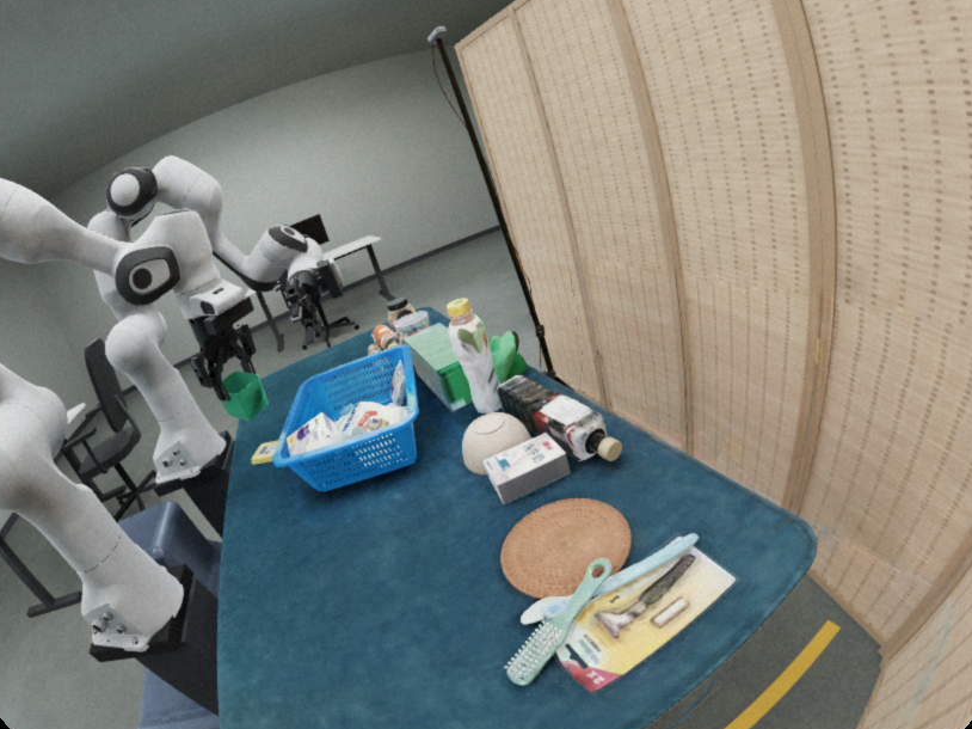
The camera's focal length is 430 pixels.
Tell me: the white milk carton near x=540, y=471 or the white bottle near x=472, y=334, which is nearer the camera? Answer in JSON.
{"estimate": "white milk carton"}

Can you tell how far the blue basket near x=314, y=392 is from the camera? (in centimeters) Roughly is fine. Answer in JSON.
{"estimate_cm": 92}

